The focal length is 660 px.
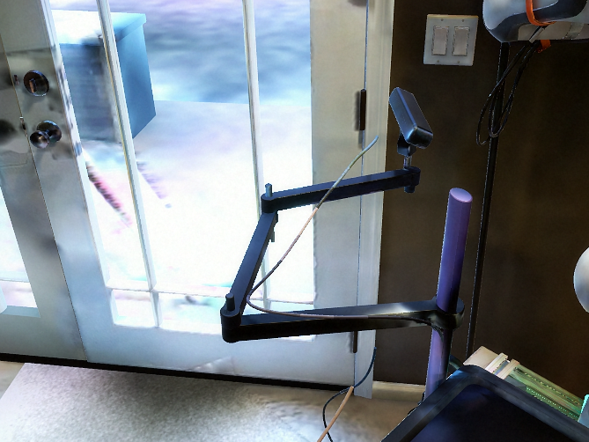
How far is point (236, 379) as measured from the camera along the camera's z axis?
2.19 metres

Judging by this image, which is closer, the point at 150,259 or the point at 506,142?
the point at 506,142

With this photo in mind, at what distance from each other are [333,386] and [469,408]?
133.4 centimetres

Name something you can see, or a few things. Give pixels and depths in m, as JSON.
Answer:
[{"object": "black floor lamp", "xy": [489, 185], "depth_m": 1.437}]

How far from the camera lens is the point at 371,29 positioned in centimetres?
148.2

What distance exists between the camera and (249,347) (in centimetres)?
210.0

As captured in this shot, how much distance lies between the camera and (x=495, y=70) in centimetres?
149.8

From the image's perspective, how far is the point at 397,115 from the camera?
104.2 cm

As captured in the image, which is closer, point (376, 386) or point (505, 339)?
point (505, 339)

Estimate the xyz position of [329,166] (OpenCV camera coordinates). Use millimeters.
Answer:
(91, -140, 1700)

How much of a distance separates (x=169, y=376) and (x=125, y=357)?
15.9 centimetres

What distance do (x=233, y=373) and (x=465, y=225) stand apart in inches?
60.51

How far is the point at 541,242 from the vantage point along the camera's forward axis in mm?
1729

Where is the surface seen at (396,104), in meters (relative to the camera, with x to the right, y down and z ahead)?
(0.166, -0.189, 1.063)

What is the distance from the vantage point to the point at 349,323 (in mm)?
849

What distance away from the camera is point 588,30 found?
947 millimetres

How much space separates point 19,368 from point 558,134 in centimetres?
187.0

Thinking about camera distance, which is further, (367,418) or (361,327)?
(367,418)
